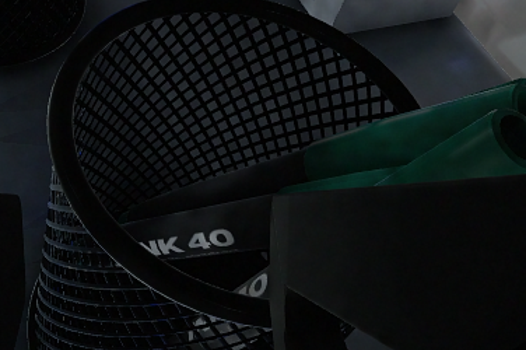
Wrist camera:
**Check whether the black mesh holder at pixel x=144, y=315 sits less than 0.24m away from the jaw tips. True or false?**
true

